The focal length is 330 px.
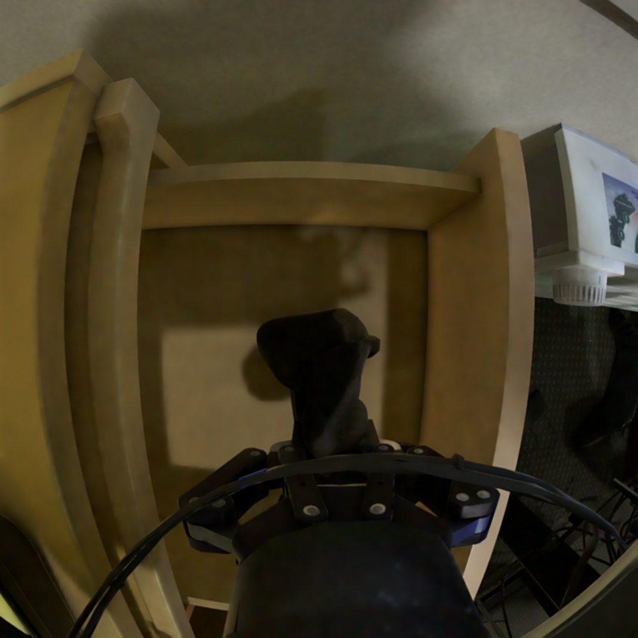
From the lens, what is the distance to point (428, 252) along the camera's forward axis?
0.290 metres

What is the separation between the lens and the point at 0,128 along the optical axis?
0.290 ft

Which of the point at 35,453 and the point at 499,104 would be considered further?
the point at 499,104

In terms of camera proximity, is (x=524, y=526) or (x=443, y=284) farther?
(x=524, y=526)

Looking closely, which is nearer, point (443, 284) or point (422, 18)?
point (422, 18)

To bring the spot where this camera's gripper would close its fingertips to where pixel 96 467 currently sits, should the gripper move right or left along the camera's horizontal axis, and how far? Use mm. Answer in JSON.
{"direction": "left", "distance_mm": 126}

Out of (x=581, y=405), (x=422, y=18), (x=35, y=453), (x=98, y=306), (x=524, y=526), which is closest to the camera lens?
(x=35, y=453)

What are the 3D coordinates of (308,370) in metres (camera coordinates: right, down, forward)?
(-0.006, 0.029, 0.182)

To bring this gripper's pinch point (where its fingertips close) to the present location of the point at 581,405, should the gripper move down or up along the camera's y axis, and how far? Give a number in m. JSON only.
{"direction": "down", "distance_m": 0.224}

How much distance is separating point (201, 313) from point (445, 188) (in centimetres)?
22.7

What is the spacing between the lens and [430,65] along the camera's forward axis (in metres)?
0.197

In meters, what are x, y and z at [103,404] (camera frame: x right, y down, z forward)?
(-0.102, 0.040, 0.128)

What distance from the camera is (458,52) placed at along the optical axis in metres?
0.174

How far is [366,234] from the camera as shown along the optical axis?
0.289 metres

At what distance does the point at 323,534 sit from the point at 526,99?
0.339 meters

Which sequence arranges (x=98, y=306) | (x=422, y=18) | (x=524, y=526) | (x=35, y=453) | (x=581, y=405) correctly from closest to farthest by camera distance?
(x=35, y=453), (x=98, y=306), (x=422, y=18), (x=524, y=526), (x=581, y=405)

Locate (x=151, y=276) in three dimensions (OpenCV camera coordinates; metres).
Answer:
(-0.162, -0.041, 0.287)

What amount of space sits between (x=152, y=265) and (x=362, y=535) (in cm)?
29.6

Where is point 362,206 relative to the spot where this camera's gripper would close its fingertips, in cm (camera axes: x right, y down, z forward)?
(2.3, -15.9, 2.1)

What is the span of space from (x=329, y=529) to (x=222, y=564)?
25.3 centimetres

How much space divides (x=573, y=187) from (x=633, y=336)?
107.5 cm

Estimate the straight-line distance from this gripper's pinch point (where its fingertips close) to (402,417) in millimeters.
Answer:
111

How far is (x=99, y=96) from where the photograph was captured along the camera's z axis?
0.352 feet

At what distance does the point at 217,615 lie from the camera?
273mm

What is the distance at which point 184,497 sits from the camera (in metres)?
0.115

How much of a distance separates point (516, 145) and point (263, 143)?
0.302 m

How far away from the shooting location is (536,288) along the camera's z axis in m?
0.513
